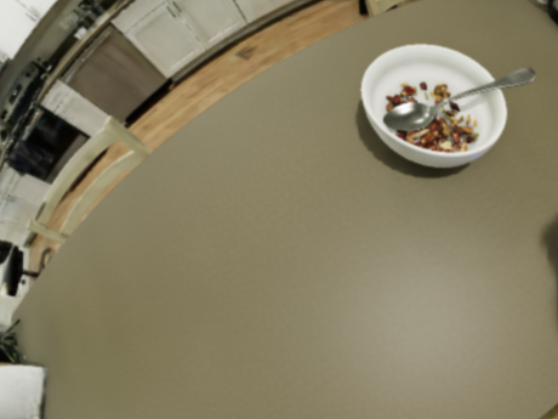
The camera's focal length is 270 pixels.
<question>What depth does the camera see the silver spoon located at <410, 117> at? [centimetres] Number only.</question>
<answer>28.1</answer>
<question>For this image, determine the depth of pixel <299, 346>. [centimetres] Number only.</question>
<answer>26.7</answer>
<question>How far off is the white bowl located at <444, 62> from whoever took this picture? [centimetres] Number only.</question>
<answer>25.6</answer>
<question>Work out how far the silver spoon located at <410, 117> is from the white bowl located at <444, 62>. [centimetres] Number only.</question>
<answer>9.2</answer>
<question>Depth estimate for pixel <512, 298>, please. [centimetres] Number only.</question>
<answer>19.8</answer>
